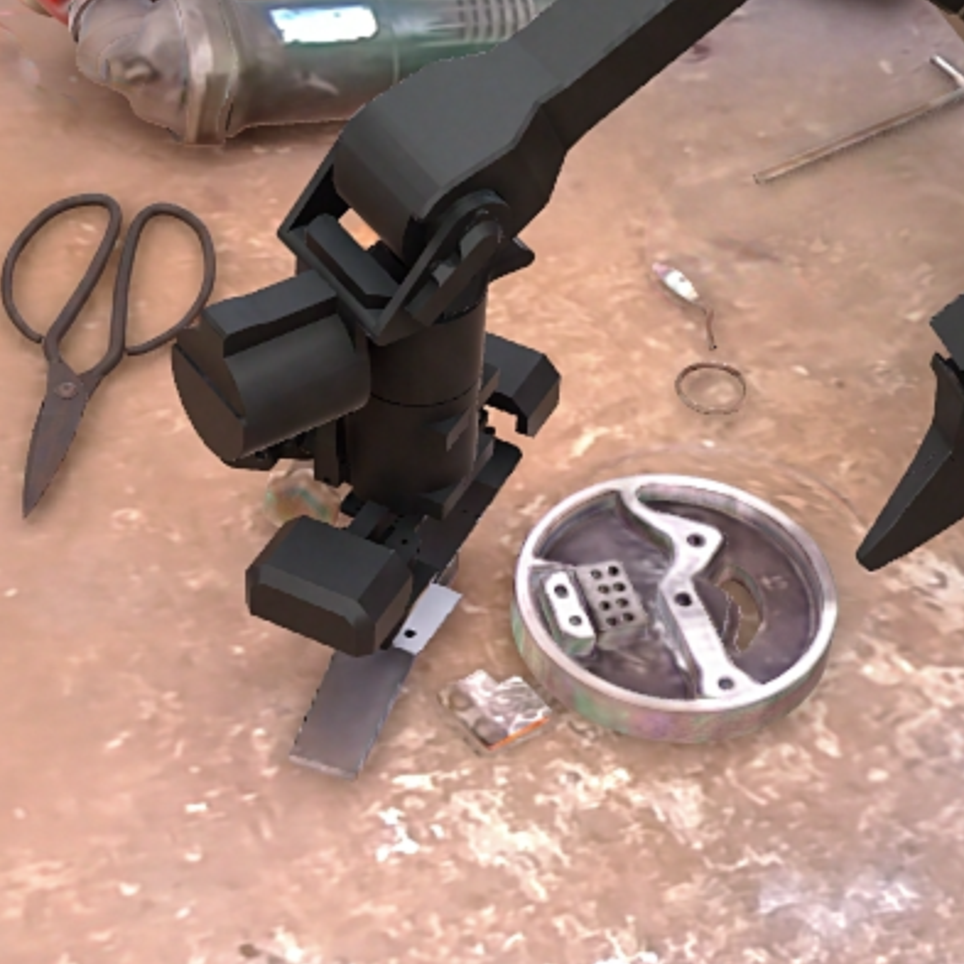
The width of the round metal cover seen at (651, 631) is 0.15 m.
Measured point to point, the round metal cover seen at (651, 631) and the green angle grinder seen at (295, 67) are 0.40 m apart.
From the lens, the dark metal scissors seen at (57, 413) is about 1.63 m away.
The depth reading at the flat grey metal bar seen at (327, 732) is 1.50 m.
